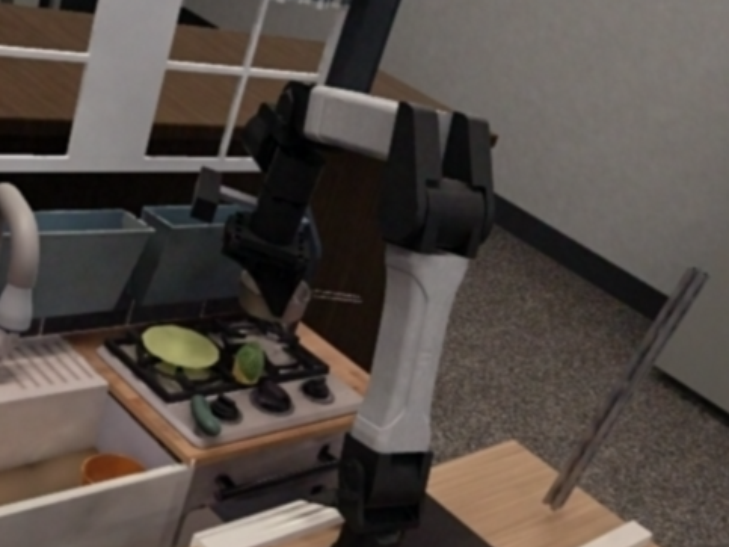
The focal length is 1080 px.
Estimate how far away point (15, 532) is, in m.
1.069
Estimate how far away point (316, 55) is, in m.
2.069
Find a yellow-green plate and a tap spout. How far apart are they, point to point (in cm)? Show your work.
Yellow-green plate: at (201, 354), depth ≈ 133.1 cm
Tap spout: at (17, 215), depth ≈ 101.3 cm
Difference across the image ≈ 18.0 cm
Depth difference = 133.1 - 101.3 = 31.8 cm
Straight-line distance = √(difference across the image² + depth difference²) = √(18.0² + 31.8²) = 36.5 cm
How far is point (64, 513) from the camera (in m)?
1.102
